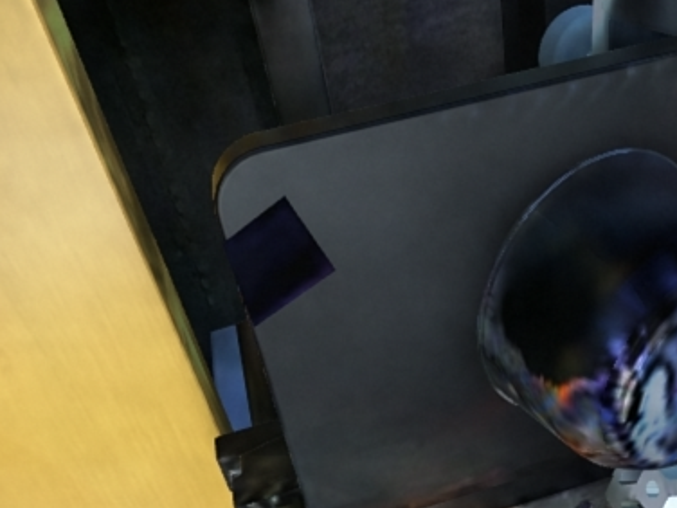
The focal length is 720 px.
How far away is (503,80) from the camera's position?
208mm

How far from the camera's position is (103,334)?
12.09 inches

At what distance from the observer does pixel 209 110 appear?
1013mm

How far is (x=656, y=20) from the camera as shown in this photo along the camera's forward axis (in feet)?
0.73

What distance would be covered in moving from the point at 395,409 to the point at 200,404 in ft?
0.41

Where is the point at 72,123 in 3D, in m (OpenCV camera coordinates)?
(-0.093, -0.044, 0.273)

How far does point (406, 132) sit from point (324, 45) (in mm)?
843

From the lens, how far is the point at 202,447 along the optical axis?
0.34 metres

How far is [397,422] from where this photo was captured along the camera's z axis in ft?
0.78

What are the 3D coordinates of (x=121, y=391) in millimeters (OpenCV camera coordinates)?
(-94, 63, 320)

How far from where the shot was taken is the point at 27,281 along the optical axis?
0.960 feet

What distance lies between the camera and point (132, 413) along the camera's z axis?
0.33 metres

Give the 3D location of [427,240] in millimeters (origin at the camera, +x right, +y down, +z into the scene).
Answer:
(27, -3, 212)

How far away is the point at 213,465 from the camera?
0.34 meters
